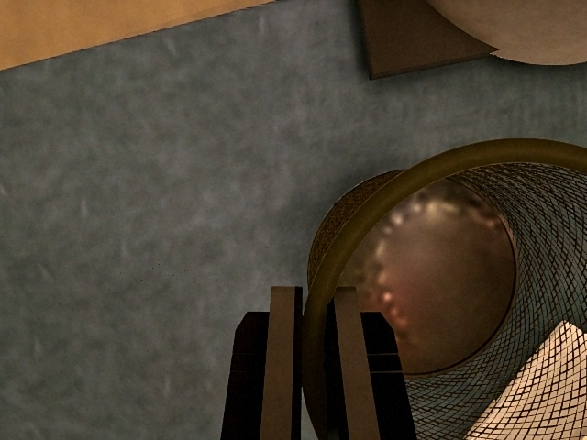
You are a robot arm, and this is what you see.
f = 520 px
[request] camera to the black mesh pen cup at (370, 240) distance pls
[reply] 196 millimeters.
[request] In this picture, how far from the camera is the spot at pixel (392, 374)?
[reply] 97 millimeters.
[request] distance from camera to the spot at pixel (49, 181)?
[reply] 233 millimeters.
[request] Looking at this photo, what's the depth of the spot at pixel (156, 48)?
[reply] 225 millimeters.
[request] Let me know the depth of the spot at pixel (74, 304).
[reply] 238 millimeters.
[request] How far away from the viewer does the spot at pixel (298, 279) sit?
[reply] 233 millimeters.
